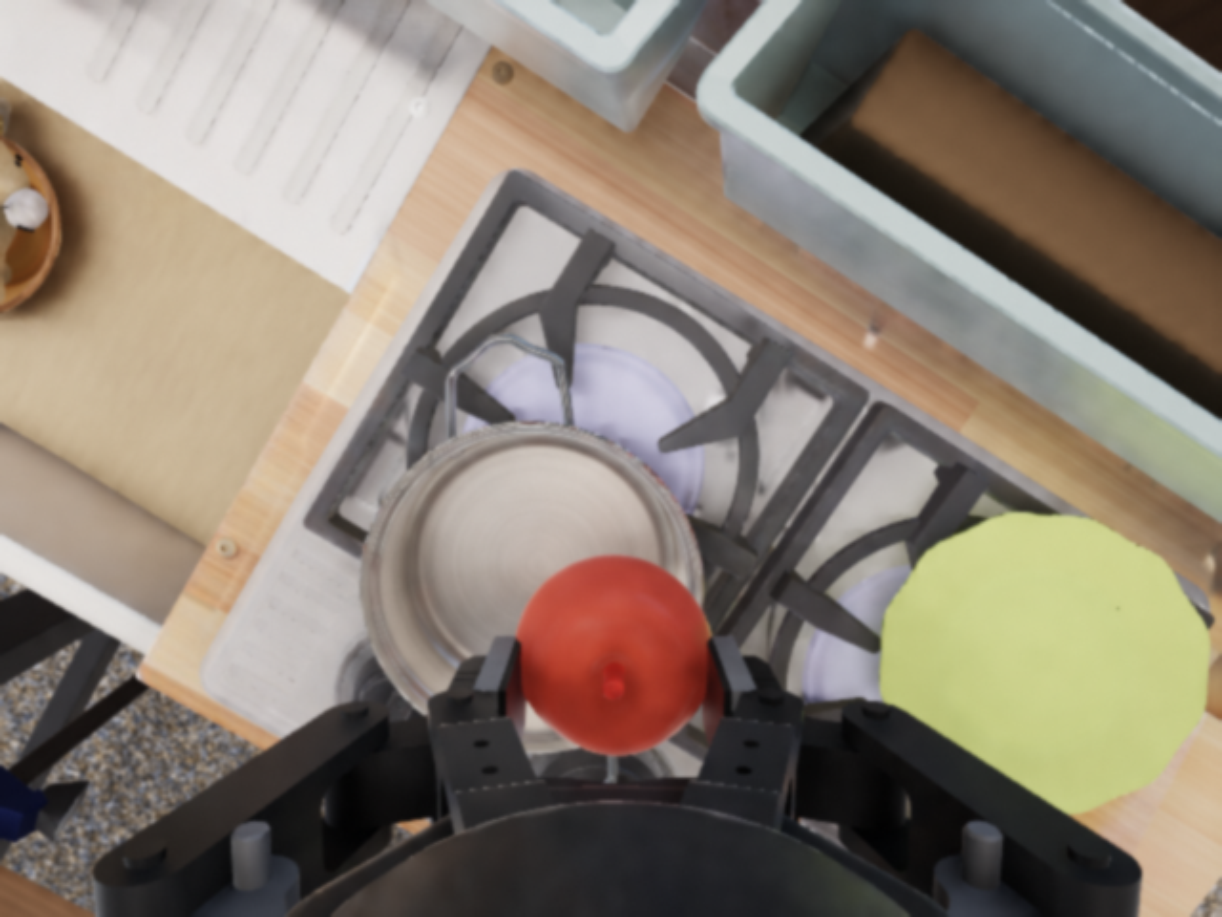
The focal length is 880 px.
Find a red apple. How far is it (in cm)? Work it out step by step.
Pixel: (587, 619)
Endpoints: (542, 582), (685, 725)
Span in the image = sqrt((685 - 542)^2 + (725 - 582)^2) = 202 px
True span ≈ 4.5 cm
Depth = focal length * true span / span in the image = 880 * 4.5 / 202 = 19.6 cm
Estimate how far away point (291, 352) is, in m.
0.394
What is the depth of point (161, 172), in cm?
29.4
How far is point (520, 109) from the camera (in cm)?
29.1
